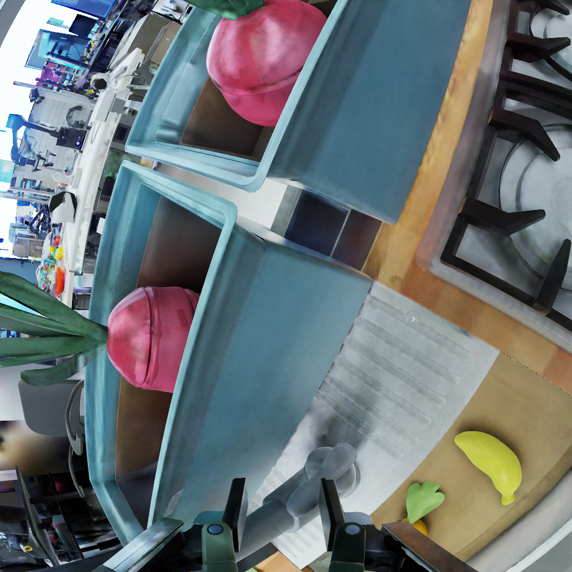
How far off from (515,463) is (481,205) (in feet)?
0.740

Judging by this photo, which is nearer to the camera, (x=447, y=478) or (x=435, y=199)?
(x=435, y=199)

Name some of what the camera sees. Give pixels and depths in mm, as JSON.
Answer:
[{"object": "faucet handle", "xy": [329, 457], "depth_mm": 160}, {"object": "red radish", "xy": [139, 351], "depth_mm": 102}, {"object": "yellow toy", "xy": [507, 474], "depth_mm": 167}]

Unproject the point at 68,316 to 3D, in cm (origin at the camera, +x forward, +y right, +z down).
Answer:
(9.5, -8.7, 1.2)

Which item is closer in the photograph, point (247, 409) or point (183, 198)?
point (183, 198)

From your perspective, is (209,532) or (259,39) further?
(209,532)

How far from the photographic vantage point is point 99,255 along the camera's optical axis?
0.128m

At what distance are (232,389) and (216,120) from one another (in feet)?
0.400

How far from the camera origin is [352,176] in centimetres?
9.5

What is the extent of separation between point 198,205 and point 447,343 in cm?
17.6

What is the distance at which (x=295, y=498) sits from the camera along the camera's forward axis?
125 mm

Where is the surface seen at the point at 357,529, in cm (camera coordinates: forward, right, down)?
(8.6, 2.8, 9.6)

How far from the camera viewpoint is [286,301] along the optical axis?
0.332 ft

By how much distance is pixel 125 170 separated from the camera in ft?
0.388

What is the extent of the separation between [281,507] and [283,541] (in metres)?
0.173

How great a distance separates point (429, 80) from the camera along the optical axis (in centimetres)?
10.8

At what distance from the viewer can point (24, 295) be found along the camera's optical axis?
0.082 meters

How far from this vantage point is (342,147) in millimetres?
82
